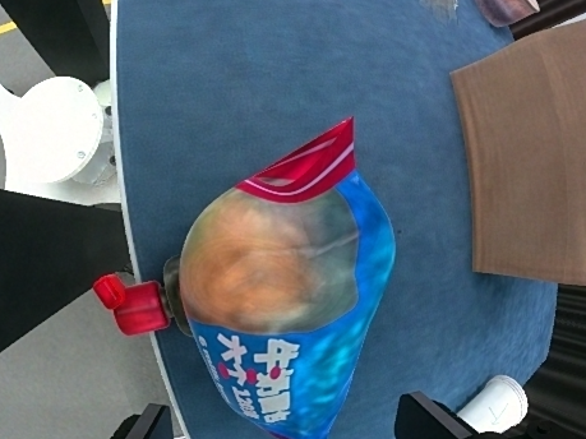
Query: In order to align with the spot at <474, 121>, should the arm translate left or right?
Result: right
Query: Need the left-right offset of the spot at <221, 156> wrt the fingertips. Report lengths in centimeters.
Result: left 3.3cm
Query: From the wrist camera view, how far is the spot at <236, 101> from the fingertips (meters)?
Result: roughly 0.183m
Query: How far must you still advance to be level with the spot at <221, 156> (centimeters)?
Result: roughly 8.3cm
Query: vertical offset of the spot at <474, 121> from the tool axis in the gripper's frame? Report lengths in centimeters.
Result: up 18.0cm
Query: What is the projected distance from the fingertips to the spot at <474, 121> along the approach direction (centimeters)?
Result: roughly 11.2cm
